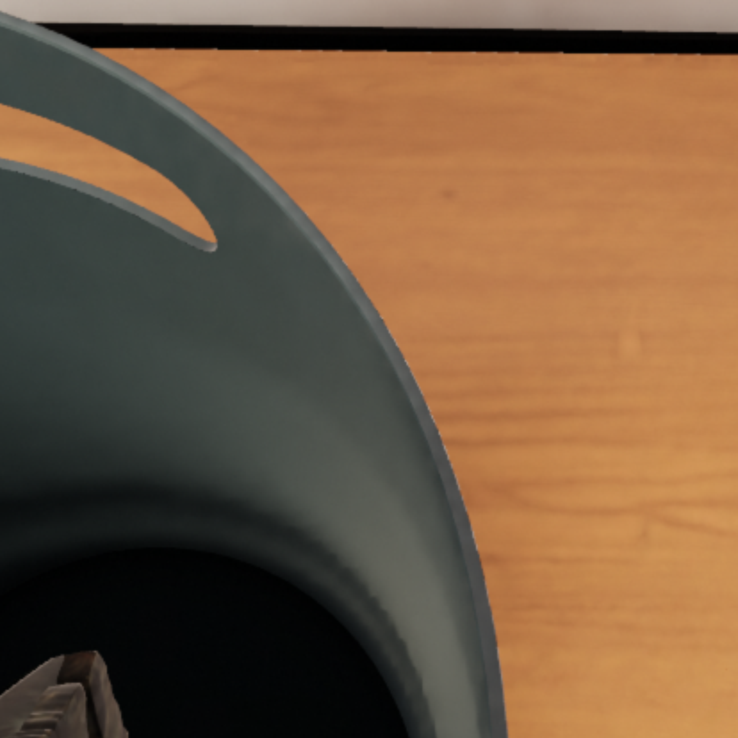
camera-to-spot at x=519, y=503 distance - 0.436 m
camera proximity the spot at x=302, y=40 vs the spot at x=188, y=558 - The spot at x=188, y=558
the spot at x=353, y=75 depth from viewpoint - 0.511 m
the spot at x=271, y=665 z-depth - 0.414 m
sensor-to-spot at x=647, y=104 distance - 0.495 m
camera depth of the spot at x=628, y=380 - 0.451 m
